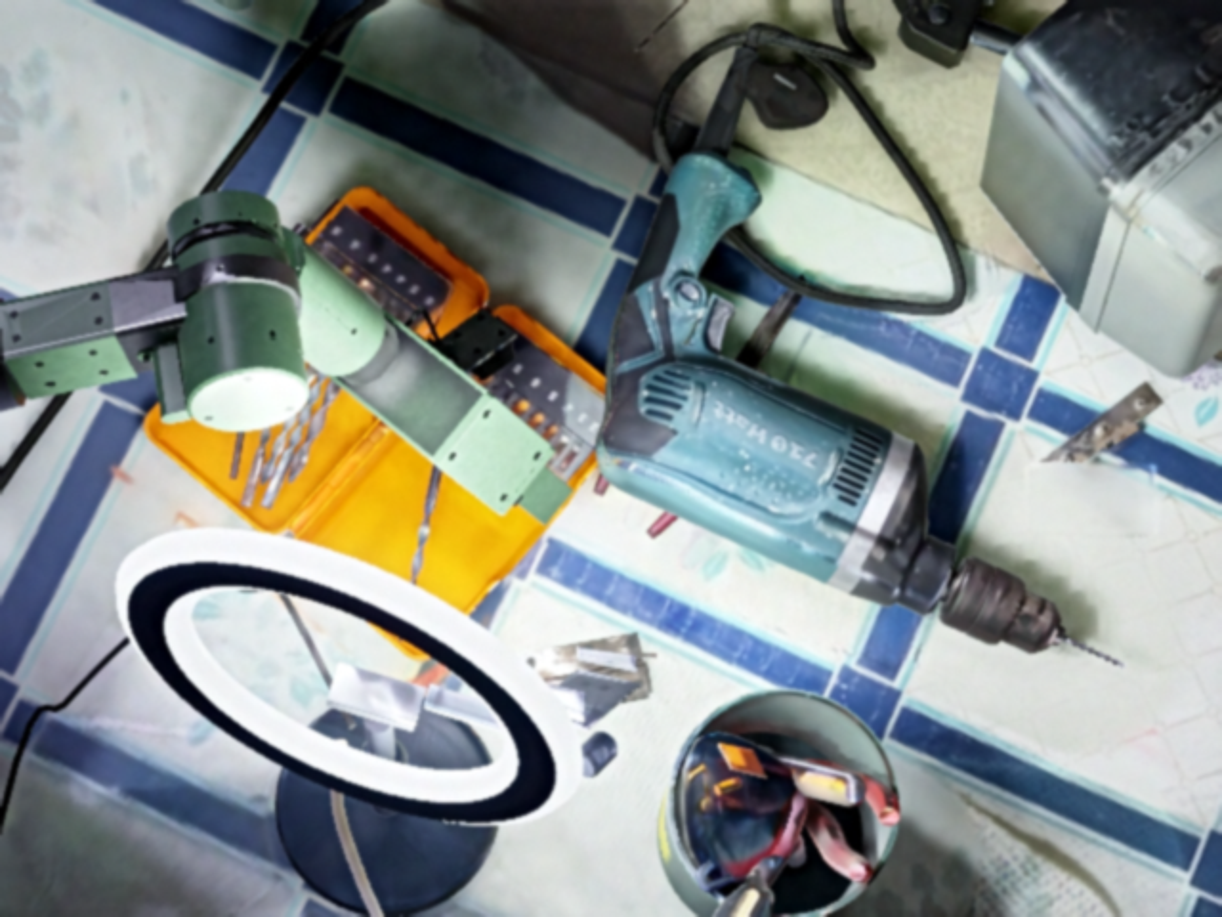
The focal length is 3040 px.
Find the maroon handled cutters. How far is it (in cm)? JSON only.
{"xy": [772, 329], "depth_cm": 176.1}
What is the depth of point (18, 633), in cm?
171.5
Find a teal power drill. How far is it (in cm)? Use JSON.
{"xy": [737, 465], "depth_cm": 167.7}
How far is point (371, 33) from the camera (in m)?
1.805
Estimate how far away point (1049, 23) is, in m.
1.631
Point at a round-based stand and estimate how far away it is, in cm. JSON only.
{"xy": [417, 862], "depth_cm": 167.5}
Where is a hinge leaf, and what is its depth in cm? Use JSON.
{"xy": [1114, 419], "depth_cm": 176.4}
